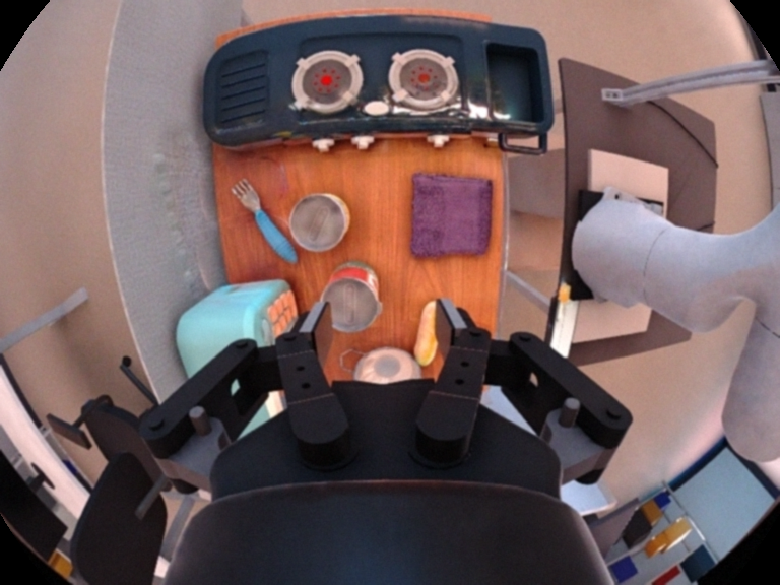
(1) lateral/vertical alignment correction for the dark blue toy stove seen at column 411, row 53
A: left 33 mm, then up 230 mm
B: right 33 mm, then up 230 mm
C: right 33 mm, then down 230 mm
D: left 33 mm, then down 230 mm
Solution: B: right 33 mm, then up 230 mm
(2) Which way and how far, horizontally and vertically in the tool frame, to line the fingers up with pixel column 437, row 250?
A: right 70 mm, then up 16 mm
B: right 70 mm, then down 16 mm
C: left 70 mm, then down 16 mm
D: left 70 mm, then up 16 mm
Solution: B: right 70 mm, then down 16 mm
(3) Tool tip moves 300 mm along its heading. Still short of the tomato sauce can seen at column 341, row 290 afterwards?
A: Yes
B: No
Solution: B: No
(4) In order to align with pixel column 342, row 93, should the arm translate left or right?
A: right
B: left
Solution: B: left
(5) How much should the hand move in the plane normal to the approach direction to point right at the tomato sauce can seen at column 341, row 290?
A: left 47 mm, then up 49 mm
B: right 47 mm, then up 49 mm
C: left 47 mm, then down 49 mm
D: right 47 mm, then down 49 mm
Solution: C: left 47 mm, then down 49 mm
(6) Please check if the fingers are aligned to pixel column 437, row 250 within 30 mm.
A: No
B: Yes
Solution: A: No
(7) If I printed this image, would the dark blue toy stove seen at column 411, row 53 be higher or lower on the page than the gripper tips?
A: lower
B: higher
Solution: B: higher
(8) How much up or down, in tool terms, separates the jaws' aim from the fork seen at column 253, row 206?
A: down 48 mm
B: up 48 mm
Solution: B: up 48 mm
